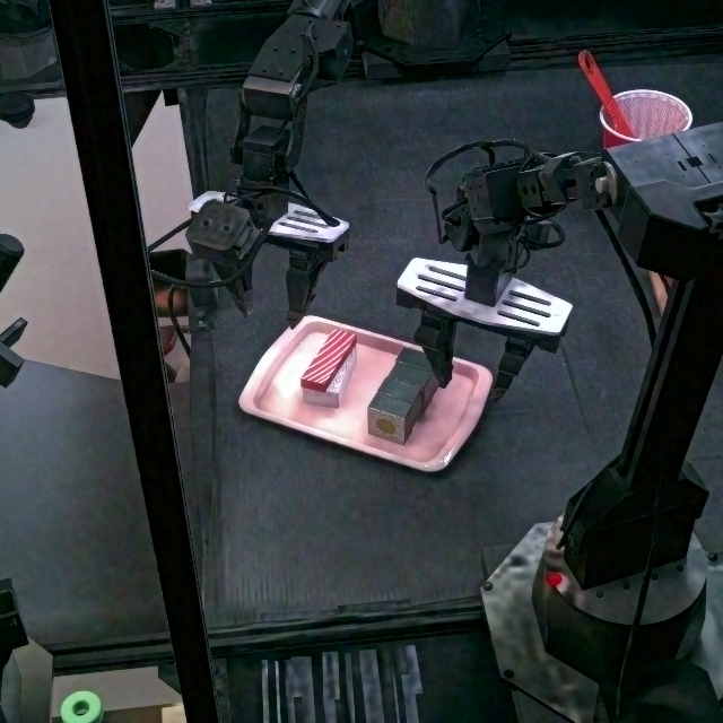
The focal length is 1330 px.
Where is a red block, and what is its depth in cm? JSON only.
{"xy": [328, 355], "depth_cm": 129.2}
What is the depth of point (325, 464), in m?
1.242
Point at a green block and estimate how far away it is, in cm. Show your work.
Location: (418, 377)
Endpoints: (399, 363), (432, 399)
Apparent span = √((432 - 399)² + (399 - 363)²) = 49 px
True span ≈ 4.9 cm
Distance = focal length · true span / apparent span = 1330 · 4.9 / 49 = 133.0 cm
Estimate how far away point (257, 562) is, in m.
1.162
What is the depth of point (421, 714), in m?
1.053
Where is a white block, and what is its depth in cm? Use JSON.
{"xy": [338, 385], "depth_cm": 128.0}
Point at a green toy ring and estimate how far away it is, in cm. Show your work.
Location: (68, 714)
Endpoints: (61, 707), (102, 707)
Apparent span = 102 - 61 = 41 px
True span ≈ 3.9 cm
Distance = focal length · true span / apparent span = 1330 · 3.9 / 41 = 126.5 cm
